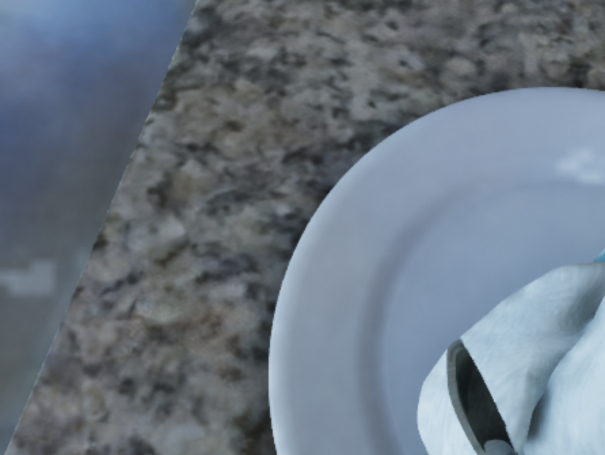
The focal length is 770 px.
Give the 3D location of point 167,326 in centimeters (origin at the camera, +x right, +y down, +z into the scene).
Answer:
(-4.1, 3.0, 24.5)

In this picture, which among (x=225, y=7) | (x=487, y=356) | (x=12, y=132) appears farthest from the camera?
(x=12, y=132)

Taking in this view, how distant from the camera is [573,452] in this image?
14.3cm

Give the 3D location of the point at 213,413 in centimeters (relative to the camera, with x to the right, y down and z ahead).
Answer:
(-2.5, 5.4, 23.3)

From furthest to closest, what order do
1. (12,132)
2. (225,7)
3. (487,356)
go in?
(12,132) → (225,7) → (487,356)

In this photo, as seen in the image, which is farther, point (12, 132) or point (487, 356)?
point (12, 132)

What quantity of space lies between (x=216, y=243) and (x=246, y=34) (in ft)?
0.279

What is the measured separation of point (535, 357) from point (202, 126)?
0.159 metres

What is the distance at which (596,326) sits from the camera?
14.5 cm

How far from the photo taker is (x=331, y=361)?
228mm

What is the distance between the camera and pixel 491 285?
240mm

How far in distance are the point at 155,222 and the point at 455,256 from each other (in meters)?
0.098

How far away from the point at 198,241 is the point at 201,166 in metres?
0.028

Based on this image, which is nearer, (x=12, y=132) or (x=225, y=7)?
(x=225, y=7)

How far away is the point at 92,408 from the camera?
0.236 meters

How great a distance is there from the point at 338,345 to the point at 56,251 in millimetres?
258

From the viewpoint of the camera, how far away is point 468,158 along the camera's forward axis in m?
0.254

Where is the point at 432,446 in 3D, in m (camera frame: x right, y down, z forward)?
(0.028, 0.046, 0.167)

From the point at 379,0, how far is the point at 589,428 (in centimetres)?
19.9

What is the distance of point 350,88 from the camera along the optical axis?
277 millimetres

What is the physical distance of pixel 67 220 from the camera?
1.478 feet

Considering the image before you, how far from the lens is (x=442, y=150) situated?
0.833 feet
